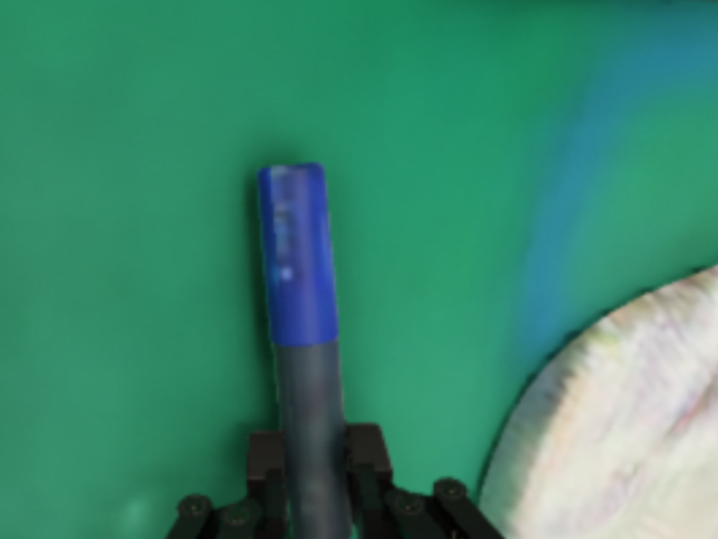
Prompt: I want the depth gap: how far behind the marker pen seen at (315, 513) is pixel (432, 231)? (in inches) Answer in a sentence.
Response: Behind the marker pen seen at (315, 513), at a greater camera distance, sits pixel (432, 231), by 1.2 inches.

Prompt: How long would a straight line from pixel (602, 383) to the marker pen seen at (315, 513) be? (in inches) Answer in a sentence.
Response: Taking depth into account, pixel (602, 383) and the marker pen seen at (315, 513) are 4.0 inches apart.

Prompt: From the camera, how far is pixel (610, 4)? (in inches) Answer in a sentence.
Response: From the lens, pixel (610, 4) is about 8.7 inches away.

Prompt: How far does pixel (602, 383) lie from the point of view of this shot? (in inches) Answer in a sentence.
Response: The depth at pixel (602, 383) is 8.5 inches.

Prompt: Taking depth into account, what's the distance between pixel (640, 377) and pixel (432, 231)? (in inches) Answer in a sentence.
Response: Going straight from pixel (640, 377) to pixel (432, 231) covers 3.3 inches.

